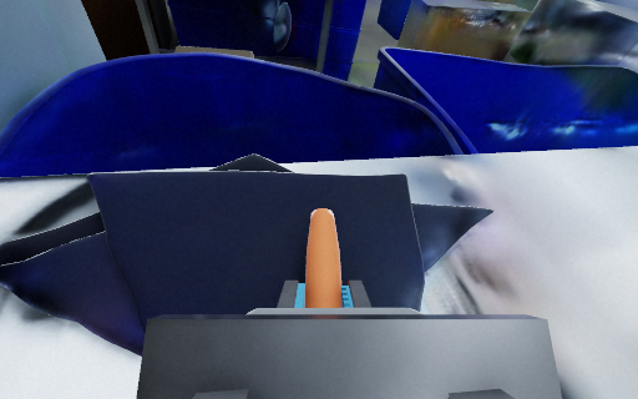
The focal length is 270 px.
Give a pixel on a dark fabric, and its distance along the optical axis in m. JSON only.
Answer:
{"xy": [34, 248], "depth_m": 0.147}

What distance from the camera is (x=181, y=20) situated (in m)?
1.501

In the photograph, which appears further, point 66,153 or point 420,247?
point 66,153

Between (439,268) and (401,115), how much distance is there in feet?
1.200

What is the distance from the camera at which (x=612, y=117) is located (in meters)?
1.164

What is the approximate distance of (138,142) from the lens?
519 millimetres

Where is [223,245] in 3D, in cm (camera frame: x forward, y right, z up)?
(15.9, -5.5, -2.6)

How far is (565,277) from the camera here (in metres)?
0.202

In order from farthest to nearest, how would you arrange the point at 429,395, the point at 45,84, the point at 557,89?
1. the point at 557,89
2. the point at 45,84
3. the point at 429,395

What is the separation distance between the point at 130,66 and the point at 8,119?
0.180 metres

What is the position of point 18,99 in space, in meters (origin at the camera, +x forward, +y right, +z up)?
(0.412, -0.454, 0.151)

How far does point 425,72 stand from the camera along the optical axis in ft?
3.143

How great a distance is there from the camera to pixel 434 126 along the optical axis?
45.3 cm

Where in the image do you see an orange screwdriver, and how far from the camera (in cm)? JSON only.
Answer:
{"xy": [320, 240], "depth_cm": 13.2}

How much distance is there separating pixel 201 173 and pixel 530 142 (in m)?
1.635

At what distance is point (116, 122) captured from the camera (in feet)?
1.541

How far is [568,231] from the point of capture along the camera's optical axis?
23.7 cm

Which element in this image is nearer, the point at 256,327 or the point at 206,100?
the point at 256,327

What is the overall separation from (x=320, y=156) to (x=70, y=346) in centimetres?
50.9
